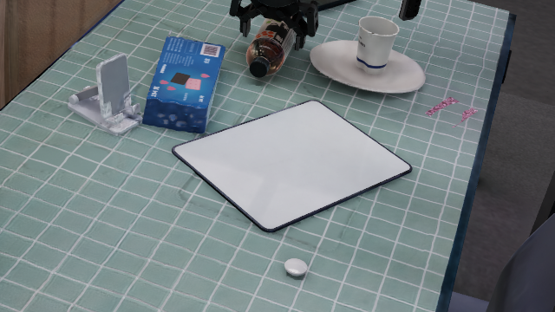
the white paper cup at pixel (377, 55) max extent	0.10 m
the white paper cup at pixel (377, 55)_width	0.06 m
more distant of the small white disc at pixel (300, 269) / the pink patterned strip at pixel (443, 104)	the pink patterned strip
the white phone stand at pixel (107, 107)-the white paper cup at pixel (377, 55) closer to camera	the white phone stand
